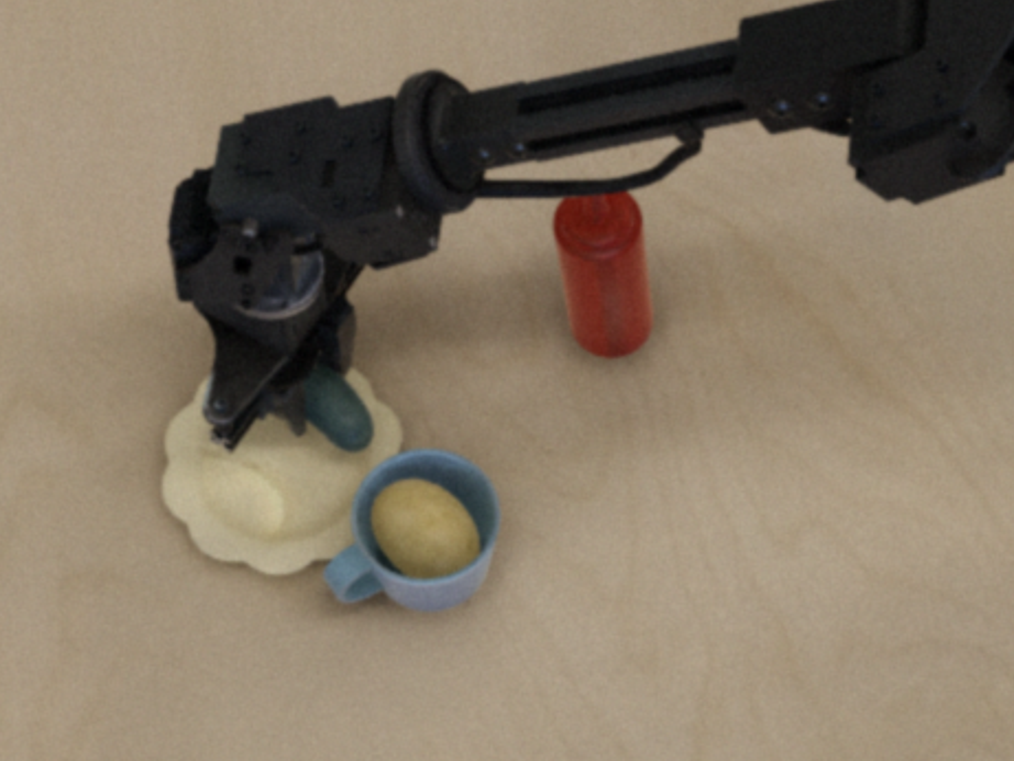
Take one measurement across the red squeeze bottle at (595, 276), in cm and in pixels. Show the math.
True size ≈ 3.4 cm
Opposite edges: (563, 281), (648, 269)
Size in the image = sqrt((648 - 563)^2 + (281 - 269)^2) = 86 px
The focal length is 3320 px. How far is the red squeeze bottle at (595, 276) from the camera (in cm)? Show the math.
Distance = focal length * true size / size in the image = 3320 * 3.4 / 86 = 131.3 cm
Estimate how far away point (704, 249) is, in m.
1.36
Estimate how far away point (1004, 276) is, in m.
1.35
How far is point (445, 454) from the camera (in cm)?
128.0
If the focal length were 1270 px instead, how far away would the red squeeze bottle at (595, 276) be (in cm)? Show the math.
Distance = focal length * true size / size in the image = 1270 * 3.4 / 86 = 50.2 cm
